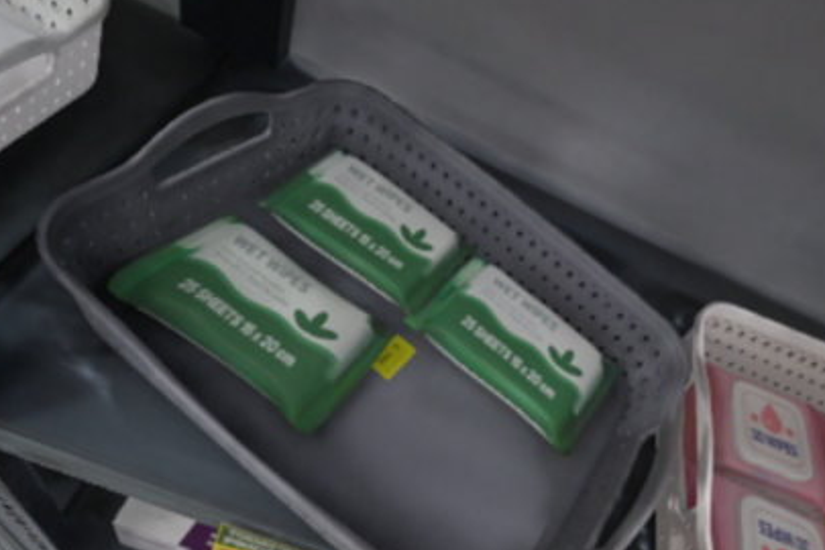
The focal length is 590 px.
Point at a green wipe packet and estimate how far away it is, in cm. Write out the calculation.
Location: (267, 341)
Endpoints: (162, 245), (354, 387)
Span in pixels = sqrt((354 - 162)^2 + (387 - 245)^2) = 239 px
Actual span ≈ 14.8 cm
Depth = focal length * actual span / span in pixels = 590 * 14.8 / 239 = 36.5 cm
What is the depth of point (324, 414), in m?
0.346
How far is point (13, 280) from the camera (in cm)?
33.9
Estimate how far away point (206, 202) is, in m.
0.395
